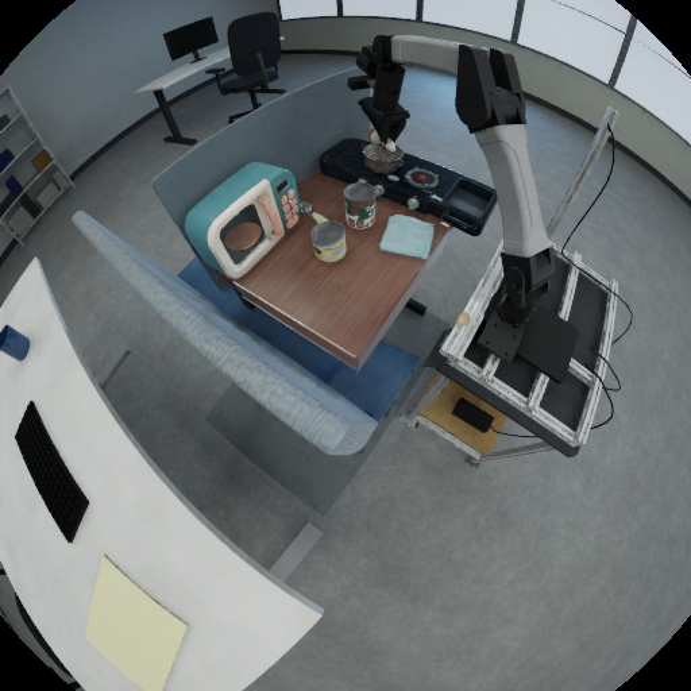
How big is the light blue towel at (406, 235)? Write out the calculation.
True size ≈ 10.4 cm
Opposite edges: (384, 231), (432, 241)
Size in the image = √((432 - 384)² + (241 - 231)²) = 49 px
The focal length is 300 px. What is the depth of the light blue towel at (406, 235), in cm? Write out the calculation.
Distance from the camera = focal length × true size / size in the image = 300 × 10.4 / 49 = 63.7 cm
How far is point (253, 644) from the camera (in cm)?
29.1
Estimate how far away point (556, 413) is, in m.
0.48
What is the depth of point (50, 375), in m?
0.50
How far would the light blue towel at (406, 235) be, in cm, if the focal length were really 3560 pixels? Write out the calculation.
Distance from the camera = focal length × true size / size in the image = 3560 × 10.4 / 49 = 755.6 cm
